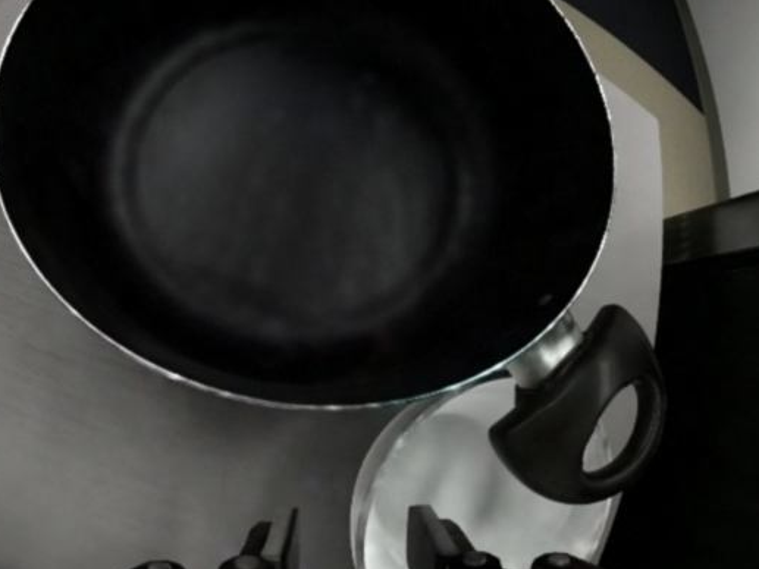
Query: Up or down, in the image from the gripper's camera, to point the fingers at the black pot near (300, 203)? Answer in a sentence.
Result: Move the hand up.
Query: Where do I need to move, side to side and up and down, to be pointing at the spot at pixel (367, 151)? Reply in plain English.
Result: Needs 1.3cm to the right and 17.0cm up to point at the spot at pixel (367, 151).
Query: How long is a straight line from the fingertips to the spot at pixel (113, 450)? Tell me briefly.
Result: 13.9cm from the fingertips.
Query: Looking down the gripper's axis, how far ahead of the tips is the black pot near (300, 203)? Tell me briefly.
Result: Roughly 9.0cm ahead of the tips.
